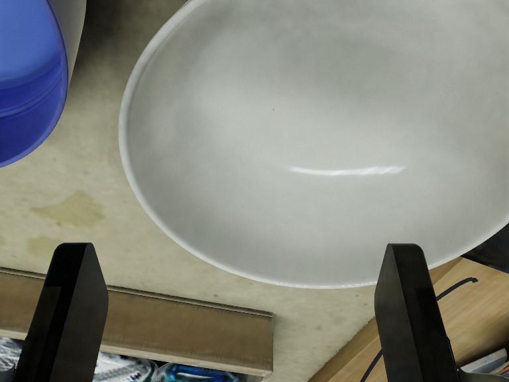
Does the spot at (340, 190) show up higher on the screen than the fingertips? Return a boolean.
True.
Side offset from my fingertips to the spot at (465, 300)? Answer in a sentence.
I need to move sideways to line up with the spot at (465, 300), and the move is 4.6 in to the right.
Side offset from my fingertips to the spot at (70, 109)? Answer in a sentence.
I need to move sideways to line up with the spot at (70, 109), and the move is 2.9 in to the left.
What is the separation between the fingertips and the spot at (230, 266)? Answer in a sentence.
From the fingertips, the distance to the spot at (230, 266) comes to 4.4 in.
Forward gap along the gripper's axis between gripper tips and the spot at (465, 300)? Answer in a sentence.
Moving straight along its axis, the tool tip reaches the level of the spot at (465, 300) after 4.0 in.
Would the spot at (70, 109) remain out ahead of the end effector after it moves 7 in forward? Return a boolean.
False
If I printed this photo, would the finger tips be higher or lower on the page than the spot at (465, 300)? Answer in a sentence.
The finger tips are higher in the photo.
